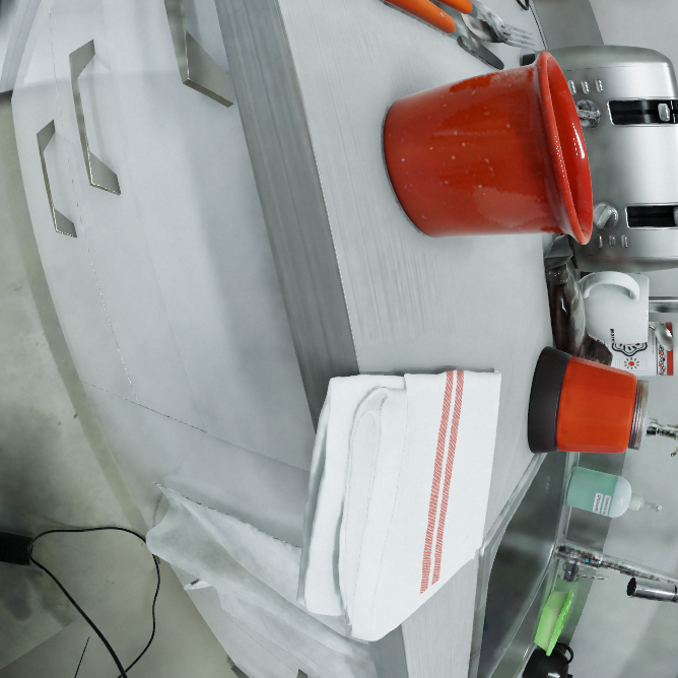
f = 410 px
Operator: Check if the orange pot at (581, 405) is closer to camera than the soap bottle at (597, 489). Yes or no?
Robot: Yes.
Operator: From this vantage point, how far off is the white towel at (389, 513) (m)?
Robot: 0.184 m.
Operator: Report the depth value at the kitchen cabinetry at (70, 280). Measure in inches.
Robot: 21.9 in.
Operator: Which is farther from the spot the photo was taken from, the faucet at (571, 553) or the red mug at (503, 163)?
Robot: The faucet.
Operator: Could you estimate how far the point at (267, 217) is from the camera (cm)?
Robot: 17.6 cm.
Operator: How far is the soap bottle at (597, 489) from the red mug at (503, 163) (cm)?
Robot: 69.1 cm.
